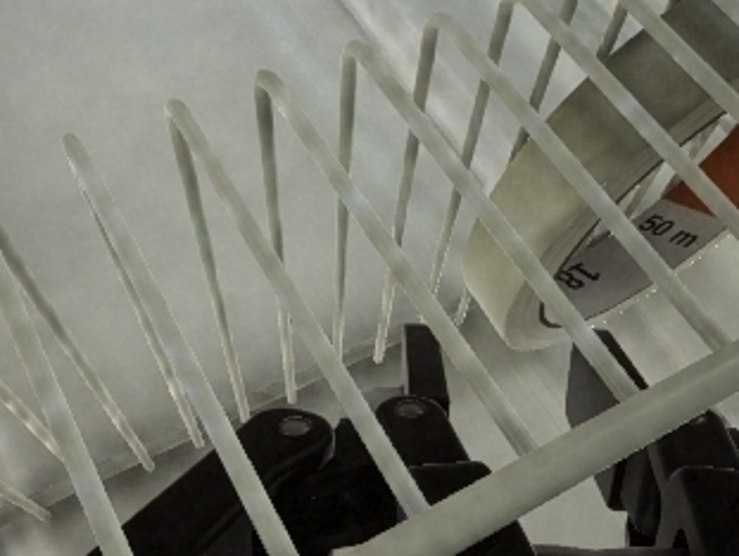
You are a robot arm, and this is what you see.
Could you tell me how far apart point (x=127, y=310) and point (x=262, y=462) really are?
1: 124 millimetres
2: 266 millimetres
1: 124 millimetres
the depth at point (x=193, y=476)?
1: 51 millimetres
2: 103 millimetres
2: 103 millimetres
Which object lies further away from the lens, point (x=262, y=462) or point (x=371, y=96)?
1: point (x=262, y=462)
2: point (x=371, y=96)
2: point (x=371, y=96)
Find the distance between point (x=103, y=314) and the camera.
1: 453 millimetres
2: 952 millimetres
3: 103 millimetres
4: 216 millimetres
4: 216 millimetres
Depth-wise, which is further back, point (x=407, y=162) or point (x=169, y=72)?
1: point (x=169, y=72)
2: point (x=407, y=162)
1: point (x=169, y=72)
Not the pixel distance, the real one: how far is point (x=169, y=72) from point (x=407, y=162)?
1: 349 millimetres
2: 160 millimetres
2: 160 millimetres
